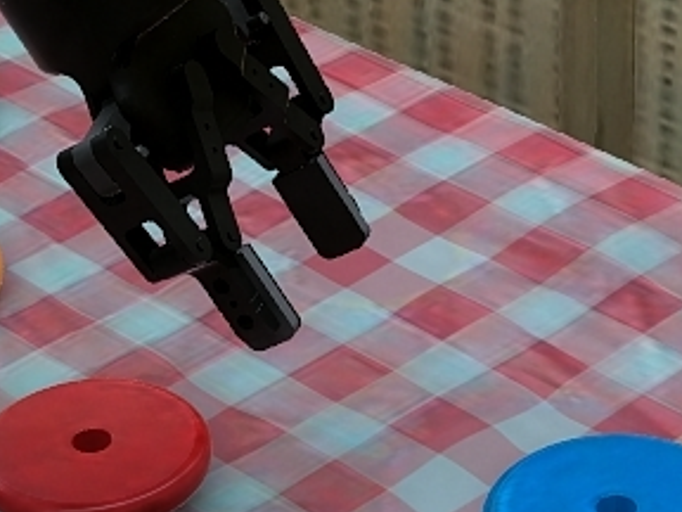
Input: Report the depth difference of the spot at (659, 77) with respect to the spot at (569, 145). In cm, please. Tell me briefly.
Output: The spot at (659, 77) is farther by 39 centimetres.
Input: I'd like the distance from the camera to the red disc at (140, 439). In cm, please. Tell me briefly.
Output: I'd estimate 143 centimetres.
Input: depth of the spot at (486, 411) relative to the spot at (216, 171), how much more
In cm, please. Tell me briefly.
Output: The spot at (486, 411) sits 25 centimetres further back.
